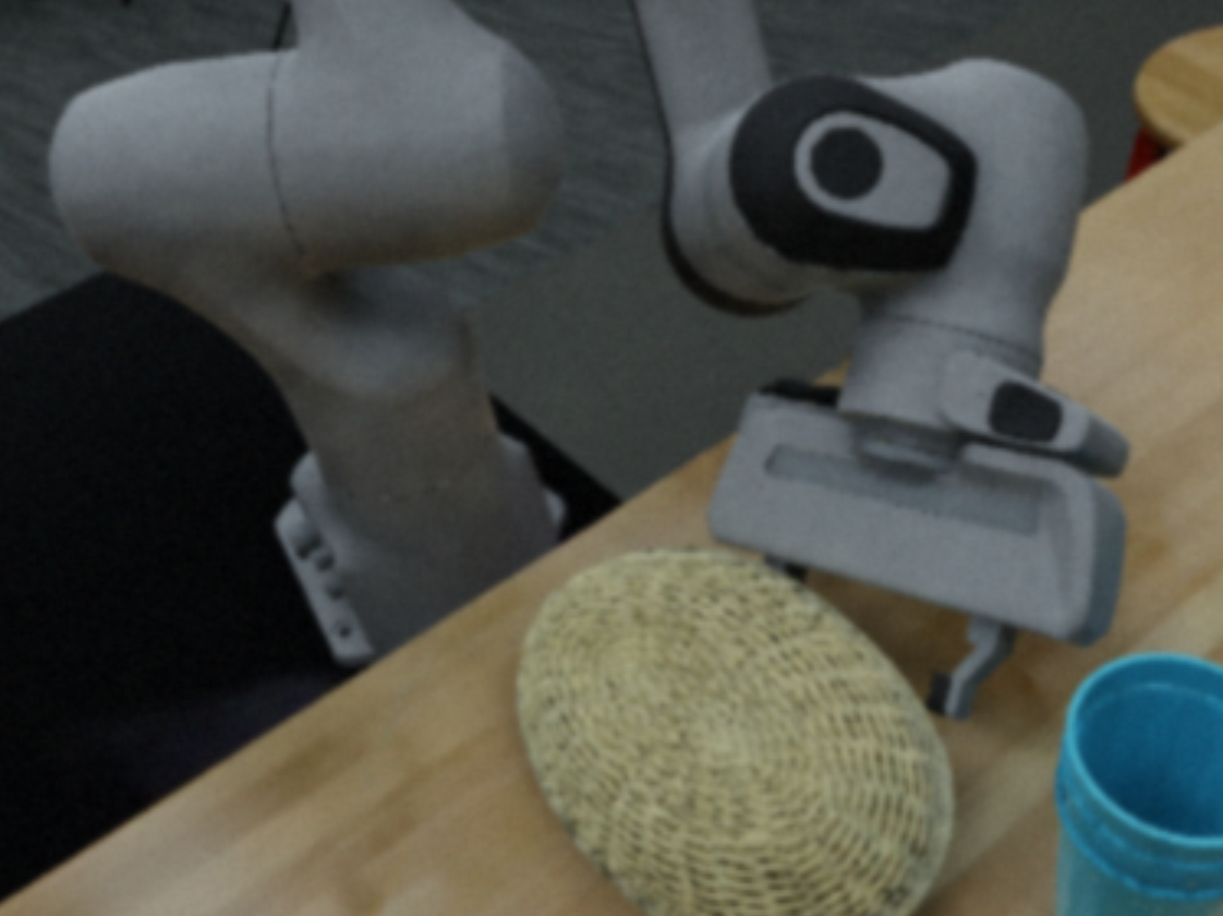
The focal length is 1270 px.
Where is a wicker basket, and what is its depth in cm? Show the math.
Location: (531, 688)
Edge pixels: (605, 879), (856, 628)
Size in the image = sqrt((856 - 605)^2 + (879 - 628)^2) = 355 px
True size: about 16.3 cm
Distance from the camera = focal length * true size / size in the image = 1270 * 16.3 / 355 = 58.3 cm
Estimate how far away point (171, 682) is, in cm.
83.5
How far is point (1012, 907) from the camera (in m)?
0.557
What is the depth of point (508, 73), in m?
0.596
